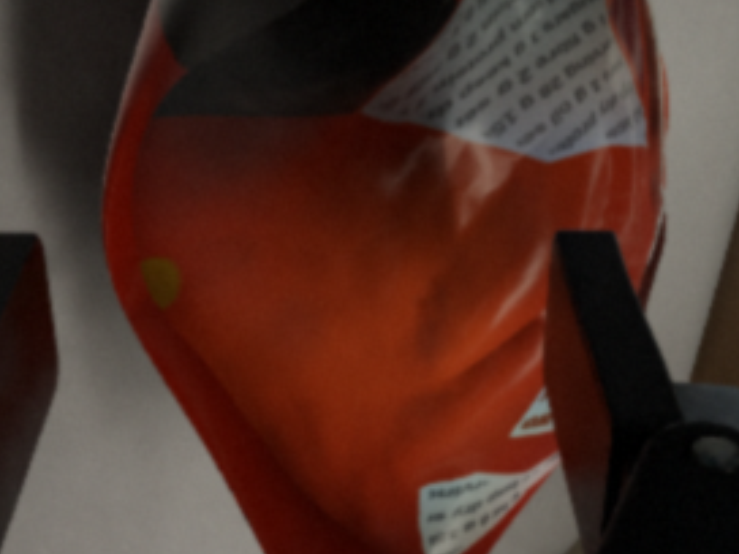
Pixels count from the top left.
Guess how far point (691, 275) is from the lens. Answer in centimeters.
50.1 cm.
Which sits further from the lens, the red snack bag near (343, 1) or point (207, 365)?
Point (207, 365).
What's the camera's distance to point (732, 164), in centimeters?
49.4 cm.
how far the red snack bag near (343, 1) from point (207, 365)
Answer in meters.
0.081 m.
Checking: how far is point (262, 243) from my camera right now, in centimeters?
18.8 cm.
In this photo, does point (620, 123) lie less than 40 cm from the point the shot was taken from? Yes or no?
Yes.
